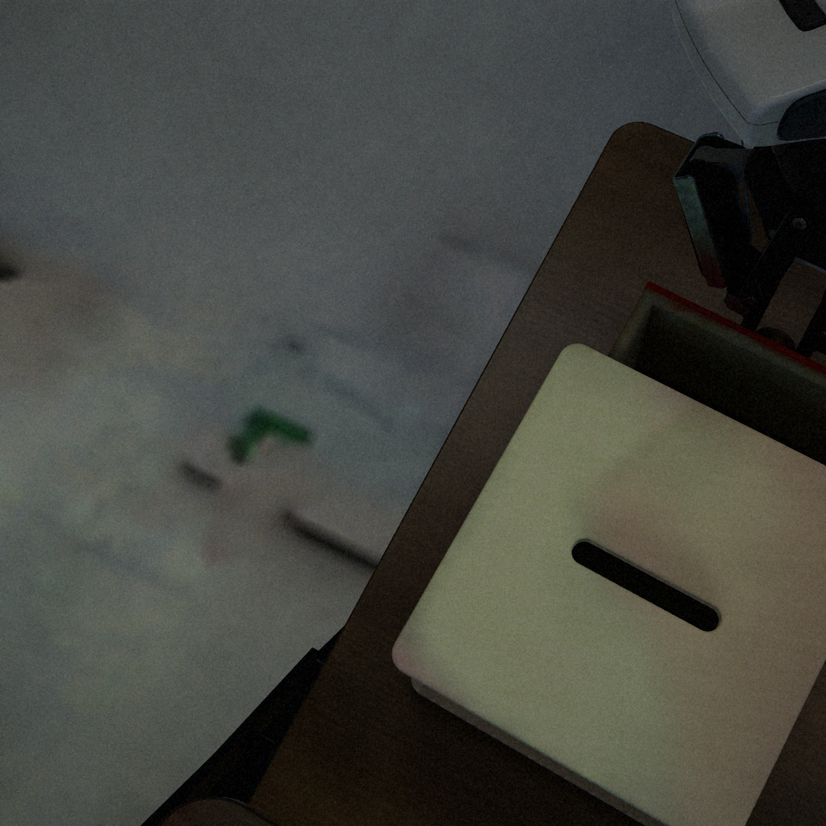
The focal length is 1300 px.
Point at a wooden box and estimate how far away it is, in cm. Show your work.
Position in the image: (682, 675)
Edge pixels: (549, 769), (793, 342)
Span in the image = √((793 − 549)² + (769 − 342)²) = 492 px
Actual span ≈ 20.6 cm
Distance = focal length × actual span / span in the image = 1300 × 20.6 / 492 = 54.4 cm
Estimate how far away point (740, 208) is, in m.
0.57
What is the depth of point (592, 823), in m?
0.59
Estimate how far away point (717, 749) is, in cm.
49.3
